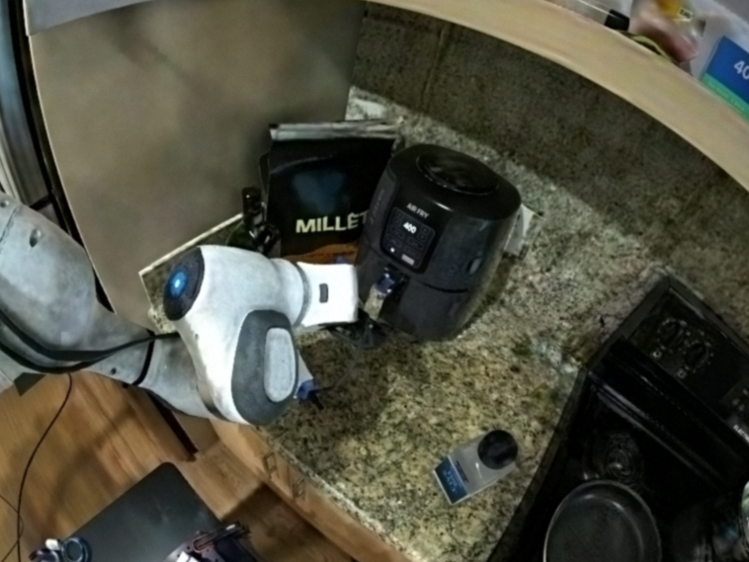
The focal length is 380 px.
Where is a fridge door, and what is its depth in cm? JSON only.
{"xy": [8, 123], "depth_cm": 27.6}
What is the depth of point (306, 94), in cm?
70.7
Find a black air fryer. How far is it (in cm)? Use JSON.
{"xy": [449, 243], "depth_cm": 59.1}
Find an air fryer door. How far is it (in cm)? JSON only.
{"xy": [403, 299], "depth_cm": 70.4}
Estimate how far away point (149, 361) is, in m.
0.332
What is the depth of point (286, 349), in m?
0.351
